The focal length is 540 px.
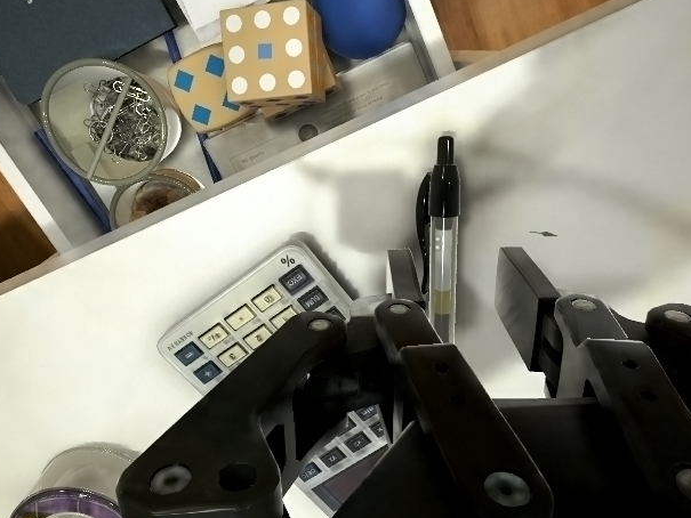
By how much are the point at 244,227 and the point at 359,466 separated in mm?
112

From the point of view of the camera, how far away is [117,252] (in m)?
0.203

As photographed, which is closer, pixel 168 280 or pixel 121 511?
pixel 121 511

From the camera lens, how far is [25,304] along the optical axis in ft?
0.690

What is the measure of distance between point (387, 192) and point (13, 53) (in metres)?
0.337

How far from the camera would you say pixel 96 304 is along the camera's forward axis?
21.1 centimetres

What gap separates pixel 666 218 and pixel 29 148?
0.414m

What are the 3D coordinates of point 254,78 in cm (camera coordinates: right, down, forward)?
(-5.7, -11.2, 33.2)

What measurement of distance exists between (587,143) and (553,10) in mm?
797

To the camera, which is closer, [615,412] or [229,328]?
[615,412]

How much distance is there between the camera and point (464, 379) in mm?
91

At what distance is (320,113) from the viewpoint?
0.389 m

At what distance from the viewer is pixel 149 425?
0.233 metres

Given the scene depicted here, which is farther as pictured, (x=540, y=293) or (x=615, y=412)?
(x=540, y=293)

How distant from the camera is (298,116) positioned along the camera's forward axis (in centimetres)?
39.0

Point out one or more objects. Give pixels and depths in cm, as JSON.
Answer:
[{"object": "pen", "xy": [440, 276], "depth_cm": 19.1}]

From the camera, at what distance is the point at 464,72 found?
0.199 m

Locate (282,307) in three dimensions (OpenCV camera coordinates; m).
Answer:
(-0.023, 0.018, 0.199)
